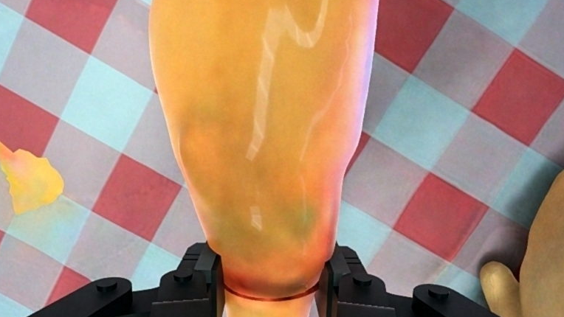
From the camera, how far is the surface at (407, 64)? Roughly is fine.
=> 23 cm
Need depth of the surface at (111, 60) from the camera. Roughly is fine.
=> 23 cm
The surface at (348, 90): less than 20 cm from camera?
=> yes
